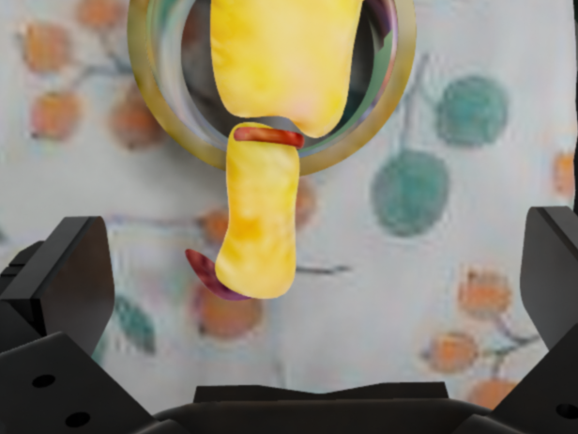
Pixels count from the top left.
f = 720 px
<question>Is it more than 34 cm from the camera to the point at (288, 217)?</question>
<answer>no</answer>
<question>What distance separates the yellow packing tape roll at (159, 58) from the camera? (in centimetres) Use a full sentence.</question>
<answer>The yellow packing tape roll at (159, 58) sits 24.1 cm from the camera.</answer>
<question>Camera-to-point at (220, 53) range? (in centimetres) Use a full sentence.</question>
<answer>From the lens, the point at (220, 53) is about 21.6 cm away.</answer>
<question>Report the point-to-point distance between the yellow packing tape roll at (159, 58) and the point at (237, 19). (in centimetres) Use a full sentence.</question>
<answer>Between the yellow packing tape roll at (159, 58) and the point at (237, 19), the distance is 4.1 cm.</answer>
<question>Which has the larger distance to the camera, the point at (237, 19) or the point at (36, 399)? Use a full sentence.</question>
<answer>In this photo, of the point at (237, 19) and the point at (36, 399), the more distant one is the point at (237, 19).</answer>
